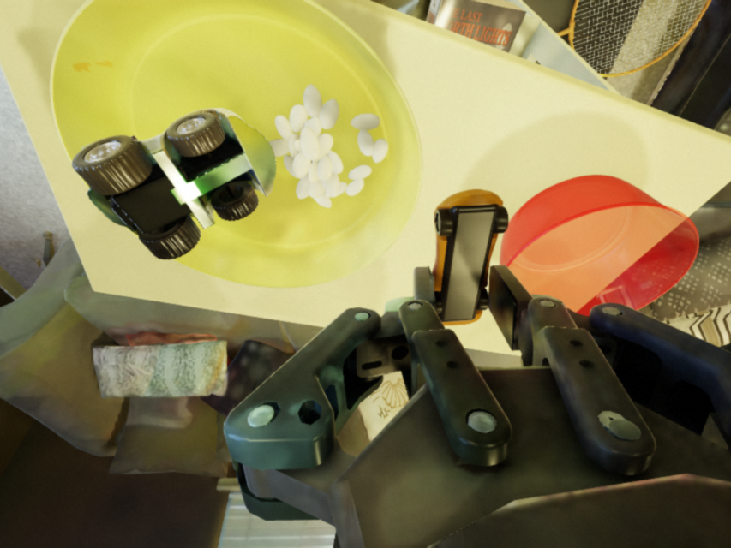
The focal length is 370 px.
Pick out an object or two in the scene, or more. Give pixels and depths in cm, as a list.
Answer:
- pumpkin seed (306,134): 20.4 cm
- small toy car (464,282): 15.8 cm

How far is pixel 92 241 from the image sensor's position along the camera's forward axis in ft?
0.913

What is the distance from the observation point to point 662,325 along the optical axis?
0.104 meters

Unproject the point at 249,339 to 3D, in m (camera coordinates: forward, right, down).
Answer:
(1.745, -0.529, 0.302)

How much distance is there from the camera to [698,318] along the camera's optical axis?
125.8 centimetres

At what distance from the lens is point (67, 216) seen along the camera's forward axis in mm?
262

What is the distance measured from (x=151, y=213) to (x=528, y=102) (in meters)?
0.204

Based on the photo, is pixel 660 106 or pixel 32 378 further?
pixel 32 378

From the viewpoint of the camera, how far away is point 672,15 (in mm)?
1084

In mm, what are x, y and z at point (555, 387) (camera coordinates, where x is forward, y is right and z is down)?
(88, 47, 28)

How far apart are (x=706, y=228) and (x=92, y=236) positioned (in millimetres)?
1660

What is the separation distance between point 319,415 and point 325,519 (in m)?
0.020

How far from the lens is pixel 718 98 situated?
3.027 feet

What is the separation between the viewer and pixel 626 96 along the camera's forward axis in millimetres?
1266

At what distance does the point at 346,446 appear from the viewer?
72.88 inches

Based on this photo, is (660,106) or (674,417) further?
(660,106)

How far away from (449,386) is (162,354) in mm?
1846

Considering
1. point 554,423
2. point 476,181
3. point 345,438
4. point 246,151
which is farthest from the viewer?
point 345,438
